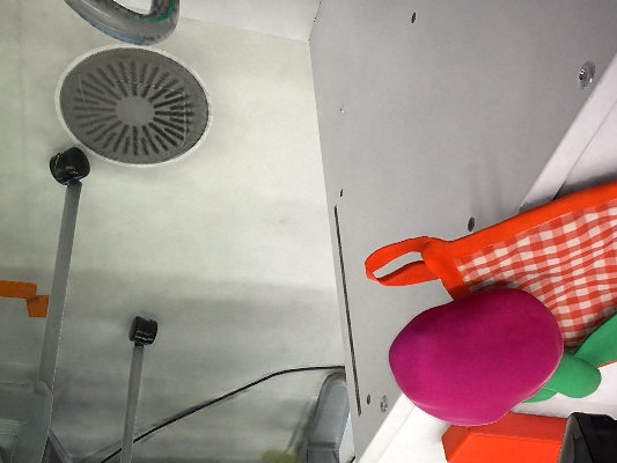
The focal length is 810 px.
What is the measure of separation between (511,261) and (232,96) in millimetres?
1000

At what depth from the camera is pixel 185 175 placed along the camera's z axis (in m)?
1.361

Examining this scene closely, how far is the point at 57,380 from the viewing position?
5.829 ft

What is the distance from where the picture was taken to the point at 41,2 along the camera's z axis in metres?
1.113

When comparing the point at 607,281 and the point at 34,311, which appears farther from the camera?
the point at 34,311

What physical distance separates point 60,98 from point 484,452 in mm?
1015

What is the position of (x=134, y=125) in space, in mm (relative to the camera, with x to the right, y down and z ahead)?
(-275, -168, 1277)

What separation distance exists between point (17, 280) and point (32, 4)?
607 mm

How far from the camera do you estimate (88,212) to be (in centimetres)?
141.0

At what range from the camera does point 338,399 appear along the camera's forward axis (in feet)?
6.073

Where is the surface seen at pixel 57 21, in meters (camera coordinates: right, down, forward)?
(-0.354, -0.296, 1.135)

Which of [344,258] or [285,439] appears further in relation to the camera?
[285,439]

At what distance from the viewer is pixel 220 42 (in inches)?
46.32

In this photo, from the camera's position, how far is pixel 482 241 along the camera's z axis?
0.923 ft

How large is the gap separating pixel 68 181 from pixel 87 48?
0.225 metres

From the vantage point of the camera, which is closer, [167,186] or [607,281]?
[607,281]

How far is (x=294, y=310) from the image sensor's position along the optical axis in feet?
5.411
